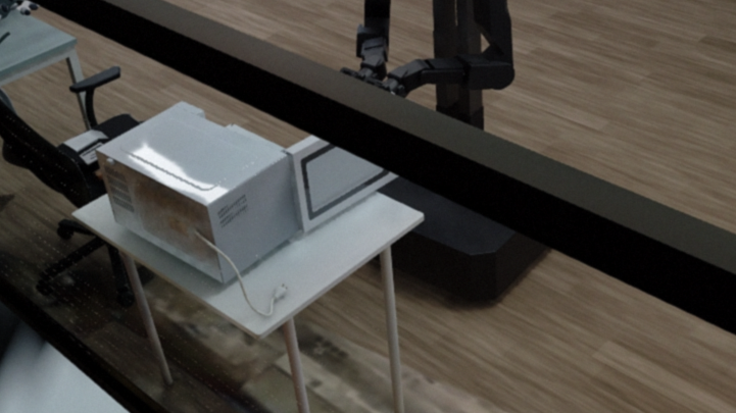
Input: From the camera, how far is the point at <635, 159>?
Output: 4.14m from the camera.
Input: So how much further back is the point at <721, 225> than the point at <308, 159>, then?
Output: The point at <721, 225> sits 1.19m further back.
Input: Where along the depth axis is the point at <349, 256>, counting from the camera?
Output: It's about 2.56m away.
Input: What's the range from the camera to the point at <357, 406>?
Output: That's 3.15m.
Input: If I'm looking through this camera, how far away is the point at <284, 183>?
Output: It's about 2.52m away.
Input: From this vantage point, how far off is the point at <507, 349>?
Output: 3.30m.
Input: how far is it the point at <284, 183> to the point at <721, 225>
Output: ~1.96m
